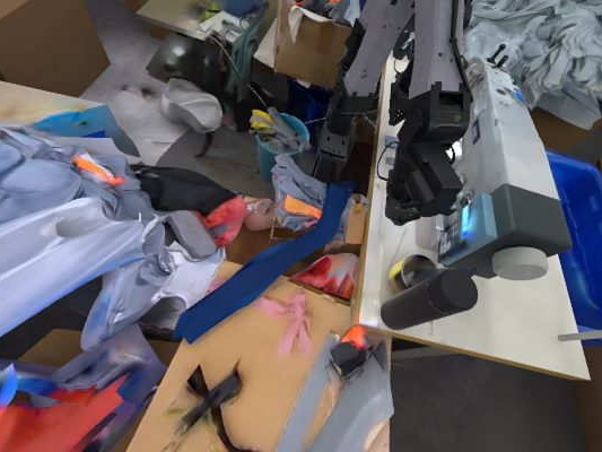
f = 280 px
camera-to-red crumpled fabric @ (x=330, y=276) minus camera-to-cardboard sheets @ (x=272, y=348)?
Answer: 118 mm
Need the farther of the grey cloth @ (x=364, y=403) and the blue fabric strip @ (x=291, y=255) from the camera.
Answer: the blue fabric strip
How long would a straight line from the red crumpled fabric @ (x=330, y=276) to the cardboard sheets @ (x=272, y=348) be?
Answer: 203 mm
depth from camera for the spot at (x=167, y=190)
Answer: 755 mm
